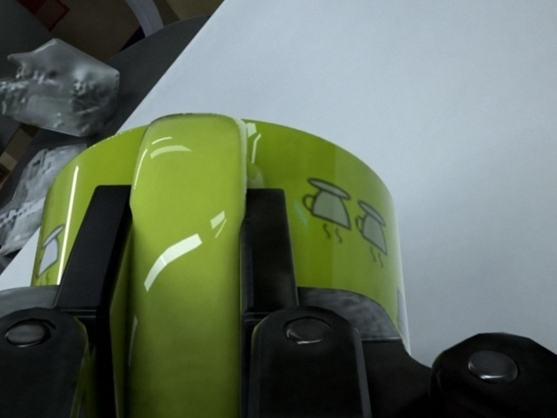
[INFO] Euclidean pixel (1, 327)–the crumpled bag at (49, 75): 1389 mm
[INFO] the crumpled bag at (49, 75)-pixel (212, 151) closer to camera: pixel (212, 151)
[INFO] far object pixel (288, 327) vs pixel (426, 177): pixel (426, 177)
[INFO] estimated depth of pixel (29, 127): 1790 mm
[INFO] pixel (407, 59) to pixel (426, 177) dist: 75 mm
